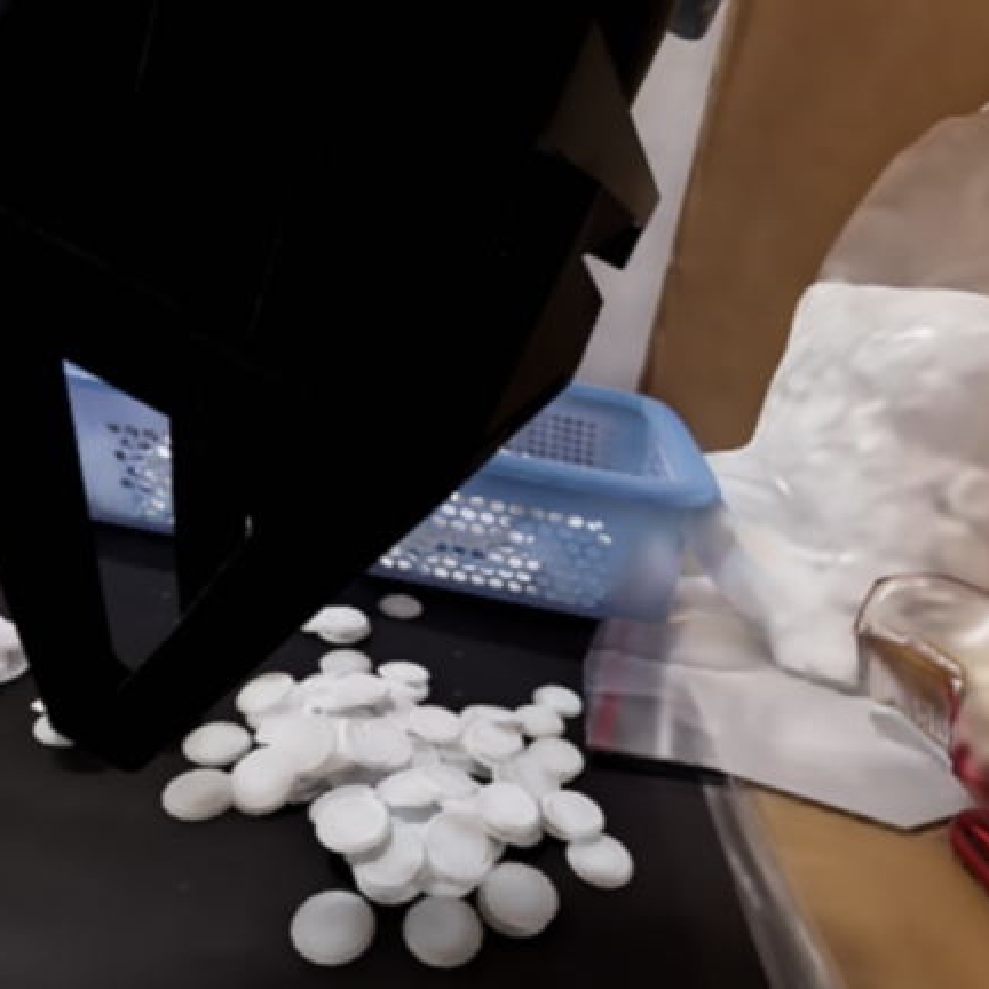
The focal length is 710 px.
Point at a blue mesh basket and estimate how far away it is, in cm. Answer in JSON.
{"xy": [635, 571], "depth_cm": 26.5}
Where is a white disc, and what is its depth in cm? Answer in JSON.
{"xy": [504, 797], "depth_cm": 17.0}
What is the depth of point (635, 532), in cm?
25.8
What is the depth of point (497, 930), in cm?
14.4
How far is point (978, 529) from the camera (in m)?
0.25
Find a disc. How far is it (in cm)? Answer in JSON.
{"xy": [431, 928], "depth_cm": 14.0}
